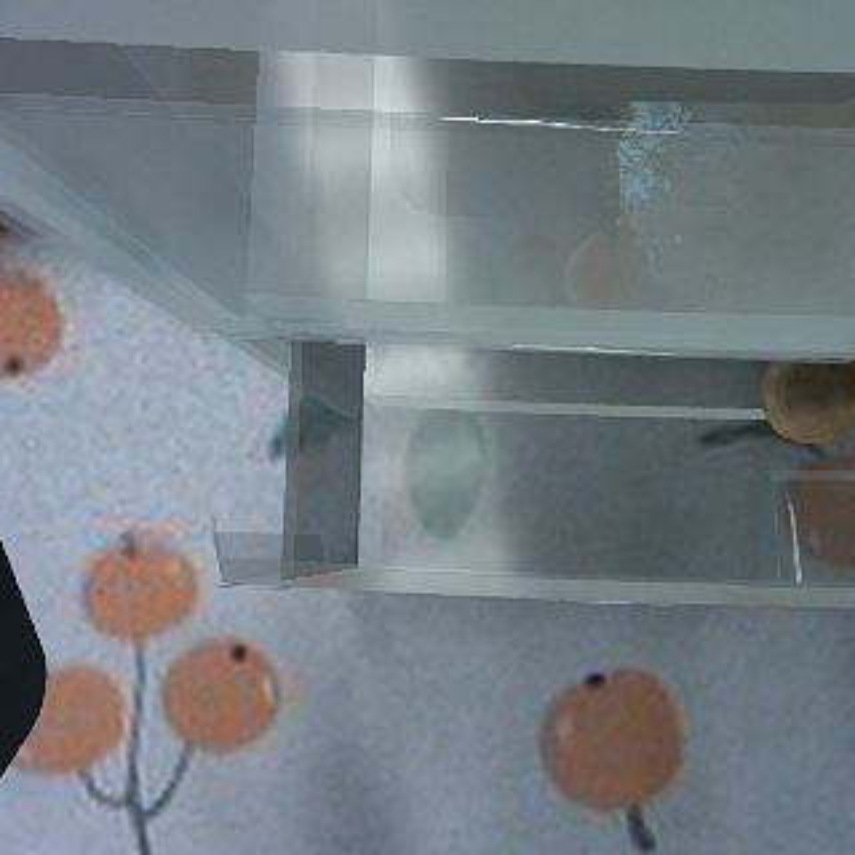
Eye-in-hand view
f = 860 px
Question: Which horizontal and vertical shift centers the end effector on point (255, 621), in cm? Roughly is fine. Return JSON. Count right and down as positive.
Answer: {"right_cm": -5, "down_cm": 6}

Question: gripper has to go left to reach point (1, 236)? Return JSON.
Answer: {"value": true}

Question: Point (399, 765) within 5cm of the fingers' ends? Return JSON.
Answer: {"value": false}

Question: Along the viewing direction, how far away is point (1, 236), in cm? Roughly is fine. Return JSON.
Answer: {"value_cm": 17}

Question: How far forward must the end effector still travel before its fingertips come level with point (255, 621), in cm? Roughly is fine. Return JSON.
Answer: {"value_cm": 6}

